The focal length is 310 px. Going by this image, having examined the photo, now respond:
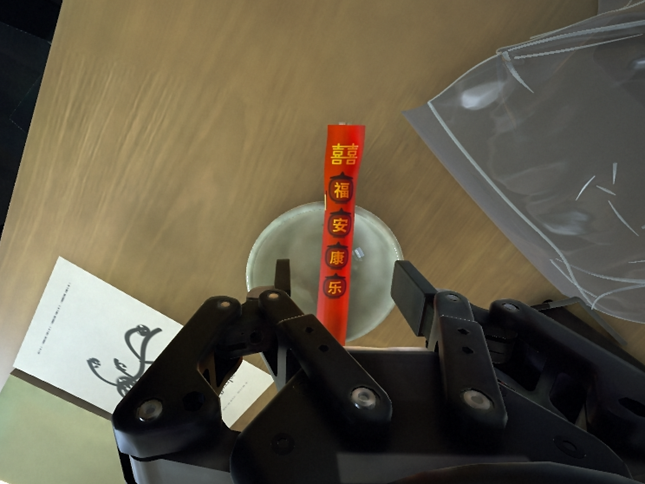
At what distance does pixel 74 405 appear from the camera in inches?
12.20

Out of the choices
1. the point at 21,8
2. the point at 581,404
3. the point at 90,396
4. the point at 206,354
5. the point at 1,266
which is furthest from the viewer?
the point at 21,8

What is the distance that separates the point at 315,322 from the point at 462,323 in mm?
46

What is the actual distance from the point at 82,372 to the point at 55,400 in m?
0.056

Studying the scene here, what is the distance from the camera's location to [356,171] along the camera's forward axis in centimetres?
23.1

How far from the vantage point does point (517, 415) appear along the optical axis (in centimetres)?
8.1

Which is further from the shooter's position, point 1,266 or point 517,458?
point 1,266

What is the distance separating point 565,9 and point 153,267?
42.5 cm

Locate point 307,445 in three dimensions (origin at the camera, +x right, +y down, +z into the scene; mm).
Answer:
(-4, 43, 67)

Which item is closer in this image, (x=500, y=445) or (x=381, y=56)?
(x=500, y=445)

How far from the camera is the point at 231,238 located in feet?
0.989

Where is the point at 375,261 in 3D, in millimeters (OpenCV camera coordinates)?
(44, 18, 292)

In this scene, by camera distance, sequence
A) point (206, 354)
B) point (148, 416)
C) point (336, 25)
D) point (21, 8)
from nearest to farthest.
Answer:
point (148, 416) → point (206, 354) → point (336, 25) → point (21, 8)

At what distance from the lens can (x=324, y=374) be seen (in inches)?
3.07

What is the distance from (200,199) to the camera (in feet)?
0.935

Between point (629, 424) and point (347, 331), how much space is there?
0.705 feet

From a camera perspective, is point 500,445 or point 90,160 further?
point 90,160

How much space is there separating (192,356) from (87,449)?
0.402m

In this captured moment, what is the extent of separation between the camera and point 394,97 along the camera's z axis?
28.0 centimetres

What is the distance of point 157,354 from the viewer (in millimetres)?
293

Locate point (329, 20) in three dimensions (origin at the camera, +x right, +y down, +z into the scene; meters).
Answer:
(0.002, -0.179, 0.254)

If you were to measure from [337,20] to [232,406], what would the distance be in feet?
1.248

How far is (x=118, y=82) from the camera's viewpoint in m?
0.244
